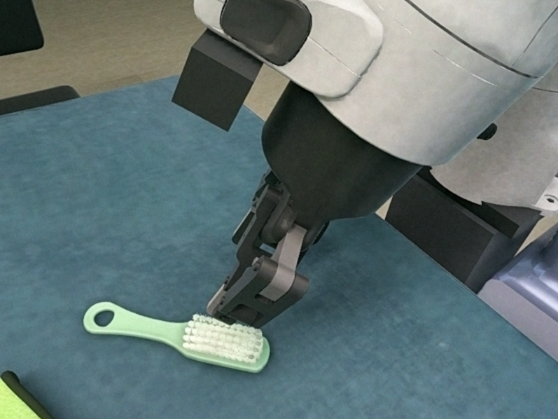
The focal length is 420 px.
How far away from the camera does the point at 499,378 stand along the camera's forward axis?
36.0 cm

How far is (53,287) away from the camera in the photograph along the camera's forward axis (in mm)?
388

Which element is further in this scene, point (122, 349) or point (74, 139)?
point (74, 139)

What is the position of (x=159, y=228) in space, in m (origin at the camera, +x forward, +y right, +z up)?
(0.455, -0.132, -0.020)

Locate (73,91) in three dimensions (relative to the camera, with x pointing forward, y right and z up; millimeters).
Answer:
(1243, -626, 358)

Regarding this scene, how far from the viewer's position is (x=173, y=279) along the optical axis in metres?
0.407

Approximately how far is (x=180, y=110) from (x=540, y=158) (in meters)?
0.478

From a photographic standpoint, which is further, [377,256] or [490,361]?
[377,256]

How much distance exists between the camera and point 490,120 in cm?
16.2

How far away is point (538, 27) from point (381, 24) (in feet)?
0.152

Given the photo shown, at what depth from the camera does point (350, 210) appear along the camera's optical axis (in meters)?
0.197

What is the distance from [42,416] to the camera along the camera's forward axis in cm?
28.4

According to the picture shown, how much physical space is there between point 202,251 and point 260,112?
177.2 centimetres

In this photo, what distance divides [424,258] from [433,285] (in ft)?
0.114

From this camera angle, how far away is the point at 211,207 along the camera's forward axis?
48.6cm

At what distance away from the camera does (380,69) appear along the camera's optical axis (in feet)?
0.473

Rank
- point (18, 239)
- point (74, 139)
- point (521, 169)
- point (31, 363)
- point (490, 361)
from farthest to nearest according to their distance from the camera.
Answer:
point (74, 139)
point (521, 169)
point (18, 239)
point (490, 361)
point (31, 363)

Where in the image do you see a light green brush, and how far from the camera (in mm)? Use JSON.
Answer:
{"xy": [223, 345], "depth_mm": 341}
